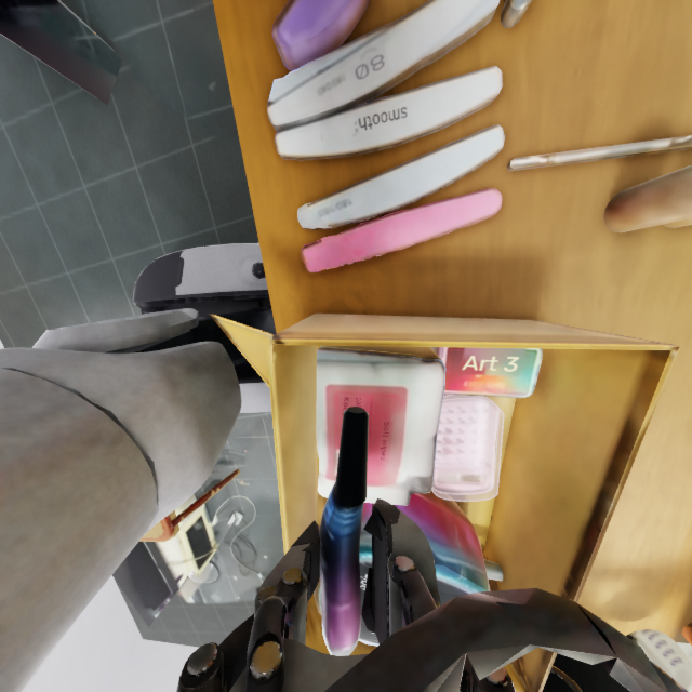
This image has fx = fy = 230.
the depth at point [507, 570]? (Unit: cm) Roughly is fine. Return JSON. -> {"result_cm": 25}
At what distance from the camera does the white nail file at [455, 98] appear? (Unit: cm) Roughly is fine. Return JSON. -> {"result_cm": 18}
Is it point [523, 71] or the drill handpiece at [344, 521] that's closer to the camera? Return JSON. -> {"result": "drill handpiece at [344, 521]"}
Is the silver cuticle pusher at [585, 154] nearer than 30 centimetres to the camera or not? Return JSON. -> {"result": true}
